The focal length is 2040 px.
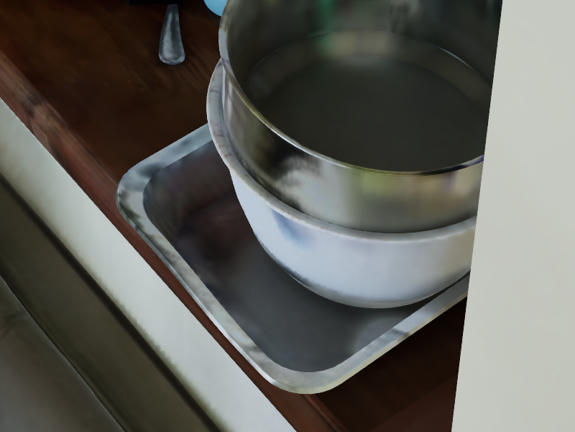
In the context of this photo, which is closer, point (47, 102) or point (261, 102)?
point (261, 102)

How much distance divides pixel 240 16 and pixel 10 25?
1.159 feet

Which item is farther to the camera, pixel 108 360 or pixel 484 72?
pixel 108 360

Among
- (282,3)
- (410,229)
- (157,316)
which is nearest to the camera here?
(410,229)

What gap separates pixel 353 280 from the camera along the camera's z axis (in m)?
1.546

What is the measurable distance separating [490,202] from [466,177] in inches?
5.13

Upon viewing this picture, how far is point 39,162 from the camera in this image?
6.839 ft

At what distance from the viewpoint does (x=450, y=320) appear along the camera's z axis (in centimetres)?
162.8

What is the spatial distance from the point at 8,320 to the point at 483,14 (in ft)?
2.235

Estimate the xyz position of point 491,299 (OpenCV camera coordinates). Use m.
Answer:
(0.139, 0.057, 1.391)

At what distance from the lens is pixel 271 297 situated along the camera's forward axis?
5.378 ft

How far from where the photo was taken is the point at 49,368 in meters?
2.007

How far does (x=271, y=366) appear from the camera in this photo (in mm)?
1522

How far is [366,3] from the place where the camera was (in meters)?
1.625

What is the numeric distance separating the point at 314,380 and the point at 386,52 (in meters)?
0.288

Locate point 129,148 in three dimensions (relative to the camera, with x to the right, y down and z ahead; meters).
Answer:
(-0.134, -0.057, 1.737)

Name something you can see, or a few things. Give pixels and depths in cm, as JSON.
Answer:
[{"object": "fork", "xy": [169, 34], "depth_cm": 181.4}, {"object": "white round bowl", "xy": [384, 275], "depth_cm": 153.3}]

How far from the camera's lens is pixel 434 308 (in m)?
1.552
